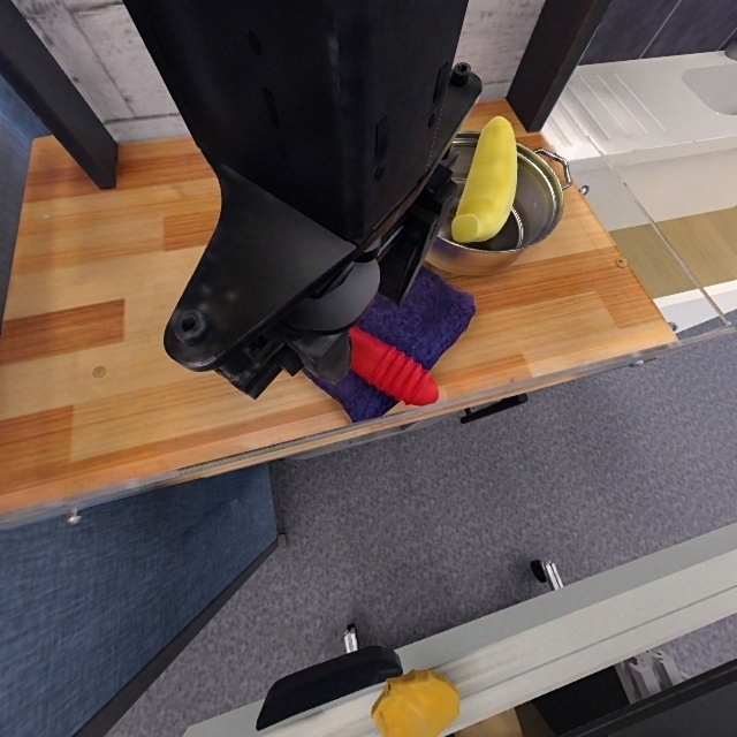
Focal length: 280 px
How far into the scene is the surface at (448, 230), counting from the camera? From the viewpoint of this photo, the surface at (448, 230) is 7.6 in away.
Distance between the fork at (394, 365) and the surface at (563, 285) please Measured in 3D, the distance from the fork at (394, 365) to the surface at (563, 285) is 5.5 in.
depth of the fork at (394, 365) The distance from the camera to the fork at (394, 365) is 5.4 in.
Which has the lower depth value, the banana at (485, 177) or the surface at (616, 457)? Between the banana at (485, 177) and the surface at (616, 457), the one more in the foreground is the banana at (485, 177).
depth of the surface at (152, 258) The surface at (152, 258) is at a depth of 7.0 in.
